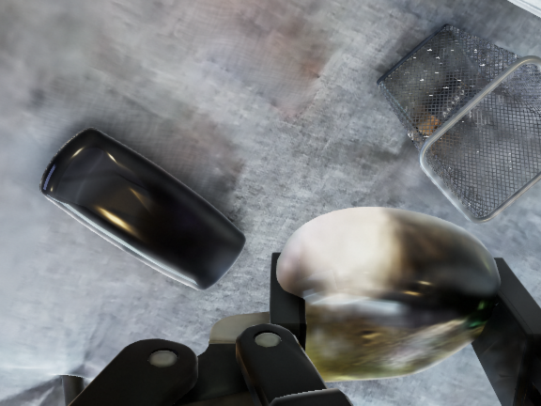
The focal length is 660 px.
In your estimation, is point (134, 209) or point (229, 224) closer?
point (134, 209)

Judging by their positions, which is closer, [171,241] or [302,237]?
[302,237]

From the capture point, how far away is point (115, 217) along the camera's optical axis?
1.472 ft

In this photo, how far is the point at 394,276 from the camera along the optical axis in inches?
5.14

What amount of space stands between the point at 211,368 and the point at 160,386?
0.053 ft

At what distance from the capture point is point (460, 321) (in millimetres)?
144

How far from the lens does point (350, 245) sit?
133 millimetres

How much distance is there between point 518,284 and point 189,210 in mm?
342

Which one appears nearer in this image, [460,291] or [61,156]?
[460,291]

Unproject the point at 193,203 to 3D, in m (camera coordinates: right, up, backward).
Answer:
(-0.054, 0.000, -0.472)

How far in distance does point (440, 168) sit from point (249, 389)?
16.04 inches

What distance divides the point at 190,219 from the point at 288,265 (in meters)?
0.337

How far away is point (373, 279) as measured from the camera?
131 mm

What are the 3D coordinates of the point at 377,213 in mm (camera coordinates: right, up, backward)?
(23, -2, -140)

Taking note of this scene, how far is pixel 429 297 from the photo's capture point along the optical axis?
0.133m

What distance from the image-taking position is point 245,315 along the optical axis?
0.140m

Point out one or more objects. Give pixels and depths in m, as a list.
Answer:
- black glasses case (117, 205): 0.446 m
- mesh stationery holder (419, 72): 0.499 m

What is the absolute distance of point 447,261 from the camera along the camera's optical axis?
0.135 metres
